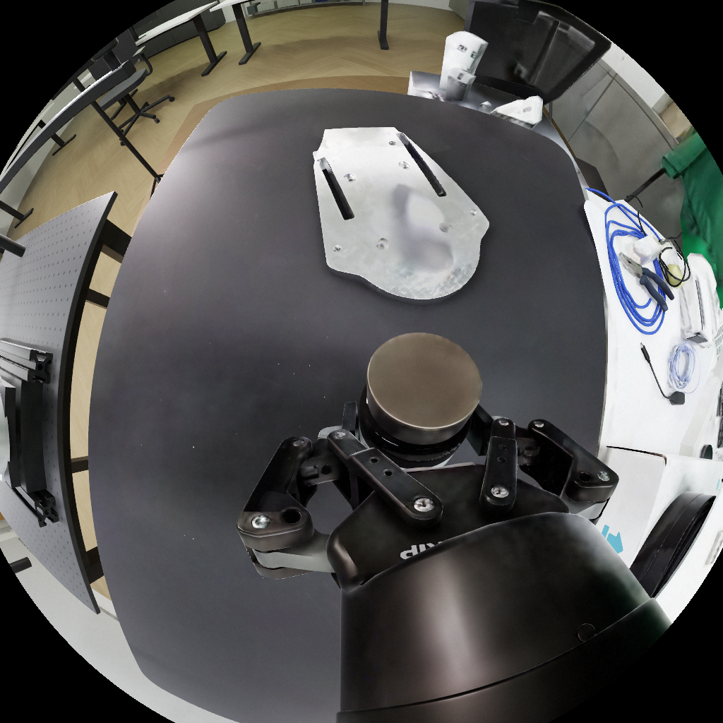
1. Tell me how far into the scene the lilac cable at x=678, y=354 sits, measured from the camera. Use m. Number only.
0.289
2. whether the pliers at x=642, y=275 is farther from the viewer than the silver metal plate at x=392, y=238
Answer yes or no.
yes
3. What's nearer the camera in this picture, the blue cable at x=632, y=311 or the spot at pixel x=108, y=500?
spot at pixel x=108, y=500
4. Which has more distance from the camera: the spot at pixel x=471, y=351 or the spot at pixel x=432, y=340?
spot at pixel x=471, y=351
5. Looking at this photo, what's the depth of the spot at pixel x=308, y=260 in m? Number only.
0.285
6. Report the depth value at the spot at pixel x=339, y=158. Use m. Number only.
0.279
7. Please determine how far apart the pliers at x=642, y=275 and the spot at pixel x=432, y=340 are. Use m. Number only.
0.520
